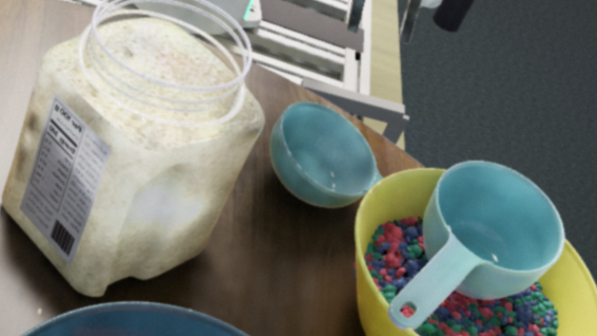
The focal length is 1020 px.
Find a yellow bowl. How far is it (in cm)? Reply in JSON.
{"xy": [575, 324], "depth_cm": 67.1}
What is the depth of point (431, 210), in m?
0.646
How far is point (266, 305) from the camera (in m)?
0.639
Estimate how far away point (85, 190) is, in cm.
54.8
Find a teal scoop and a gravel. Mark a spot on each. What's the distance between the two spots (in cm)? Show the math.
Teal scoop: pixel (506, 226), depth ≈ 70.4 cm
Gravel: pixel (405, 240), depth ≈ 68.7 cm
Offset in the image plane ≈ 7.1 cm
Depth offset = 70.4 − 68.7 = 1.7 cm
Distance = √(offset in the image plane² + depth offset²) = √(7.1² + 1.7²) = 7.3 cm
